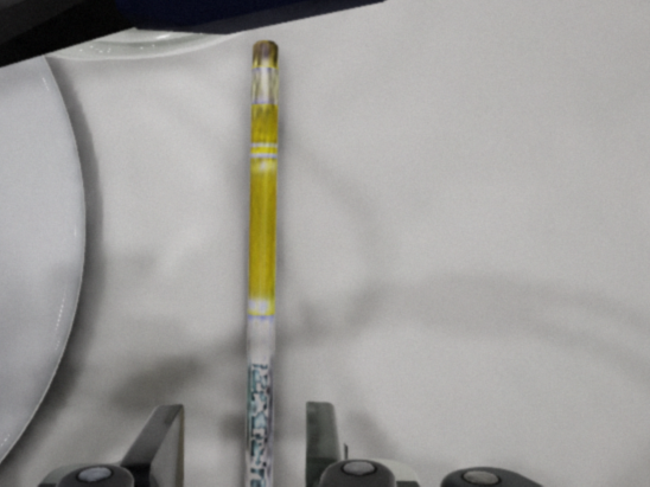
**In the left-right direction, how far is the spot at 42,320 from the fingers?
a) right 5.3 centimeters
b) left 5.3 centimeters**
b)

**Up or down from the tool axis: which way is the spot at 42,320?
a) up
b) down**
a)

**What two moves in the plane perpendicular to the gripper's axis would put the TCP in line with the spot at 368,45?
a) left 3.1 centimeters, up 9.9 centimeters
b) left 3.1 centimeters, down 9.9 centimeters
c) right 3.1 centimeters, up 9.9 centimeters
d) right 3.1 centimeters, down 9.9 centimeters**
c)

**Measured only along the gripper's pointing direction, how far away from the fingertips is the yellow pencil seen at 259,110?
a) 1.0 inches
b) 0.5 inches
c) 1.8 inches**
a)

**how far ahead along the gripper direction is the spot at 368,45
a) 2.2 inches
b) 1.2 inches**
b)

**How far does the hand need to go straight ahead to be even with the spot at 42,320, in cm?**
2.2 centimeters

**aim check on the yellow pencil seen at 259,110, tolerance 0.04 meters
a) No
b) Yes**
a)

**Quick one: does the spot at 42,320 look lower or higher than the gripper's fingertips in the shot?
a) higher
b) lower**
a)

